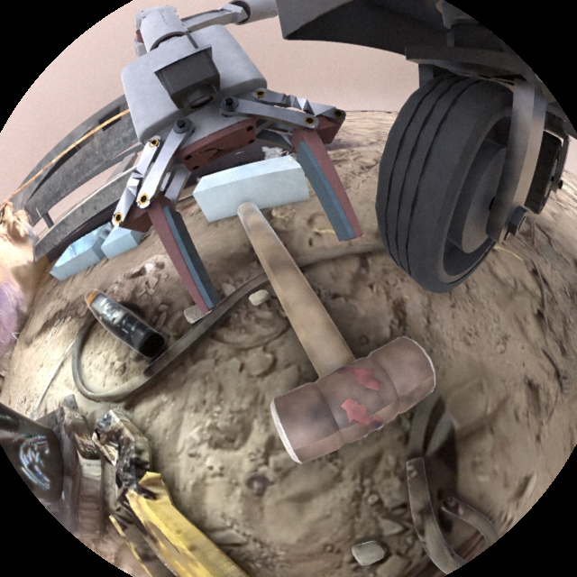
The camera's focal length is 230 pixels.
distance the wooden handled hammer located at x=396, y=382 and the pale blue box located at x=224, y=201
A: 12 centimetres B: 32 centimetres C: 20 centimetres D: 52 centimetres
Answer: B
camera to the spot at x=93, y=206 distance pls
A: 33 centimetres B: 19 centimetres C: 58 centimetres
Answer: A
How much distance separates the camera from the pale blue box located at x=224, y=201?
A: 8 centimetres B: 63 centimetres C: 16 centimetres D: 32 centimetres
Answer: D
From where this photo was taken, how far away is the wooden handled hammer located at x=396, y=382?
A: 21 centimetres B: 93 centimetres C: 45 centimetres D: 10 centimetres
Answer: D
